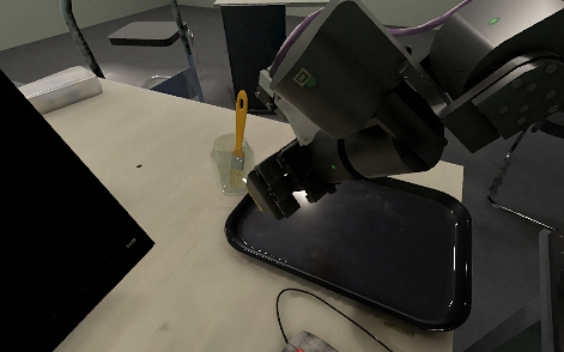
Q1. Okay, how far behind point (x=468, y=49) does point (x=223, y=249) sit in cm? Answer in JSON.
A1. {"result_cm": 26.5}

Q2. The yellow handled brush near (x=242, y=115) — depth in cm? Answer in JSON.
A2. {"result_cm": 44.8}

Q3. So how far away from us is the silvery-white box near (x=70, y=79) in this picture in cm? Answer in JSON.
A3. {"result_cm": 80.2}

Q4. I'd like the distance from the camera to point (x=91, y=252). Answer in cm. Answer in JSON.
A4. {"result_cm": 27.1}

